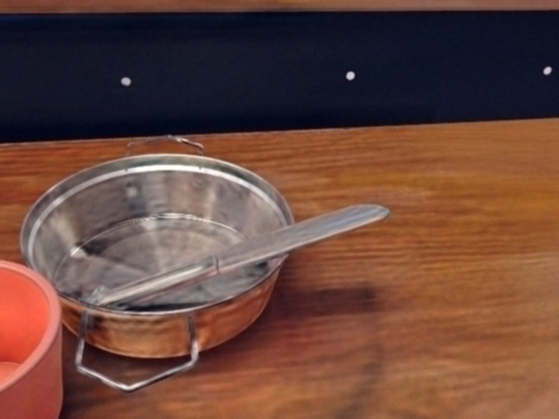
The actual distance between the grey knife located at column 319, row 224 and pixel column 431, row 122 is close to 400 mm.
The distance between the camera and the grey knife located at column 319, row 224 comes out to 231 mm.
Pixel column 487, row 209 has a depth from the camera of 315 mm.
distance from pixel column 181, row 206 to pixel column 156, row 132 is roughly 277 mm
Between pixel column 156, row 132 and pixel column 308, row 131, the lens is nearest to pixel column 308, row 131.
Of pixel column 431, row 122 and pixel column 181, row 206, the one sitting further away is pixel column 431, row 122.
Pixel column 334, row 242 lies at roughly 286 mm from the camera.
